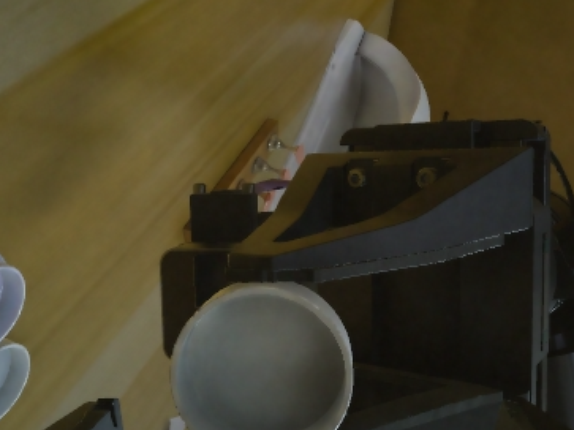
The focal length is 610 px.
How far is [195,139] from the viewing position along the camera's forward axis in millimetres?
338

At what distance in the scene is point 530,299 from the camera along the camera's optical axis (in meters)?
0.158

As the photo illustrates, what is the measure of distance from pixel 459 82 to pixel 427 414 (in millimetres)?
614

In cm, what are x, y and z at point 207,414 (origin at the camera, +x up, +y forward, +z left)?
(-3.9, 12.1, 1.6)

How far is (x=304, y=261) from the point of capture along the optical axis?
11.6 cm

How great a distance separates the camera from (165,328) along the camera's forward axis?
21.6 centimetres

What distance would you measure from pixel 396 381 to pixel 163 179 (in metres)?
0.192

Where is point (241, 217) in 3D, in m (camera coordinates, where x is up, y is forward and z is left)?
(-0.001, 0.214, 0.016)

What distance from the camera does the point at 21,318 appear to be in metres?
0.247

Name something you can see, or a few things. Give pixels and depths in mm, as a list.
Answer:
- wooden nail tip stand [264,133]: 415 mm

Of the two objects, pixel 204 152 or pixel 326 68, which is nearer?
pixel 204 152

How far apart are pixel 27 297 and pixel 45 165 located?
0.180ft

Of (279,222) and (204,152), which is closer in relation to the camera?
(279,222)

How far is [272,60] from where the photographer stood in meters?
0.406

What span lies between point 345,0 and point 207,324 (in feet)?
1.461

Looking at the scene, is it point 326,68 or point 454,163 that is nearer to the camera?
point 454,163

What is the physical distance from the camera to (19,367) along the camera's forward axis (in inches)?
9.55

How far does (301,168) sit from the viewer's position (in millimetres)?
179
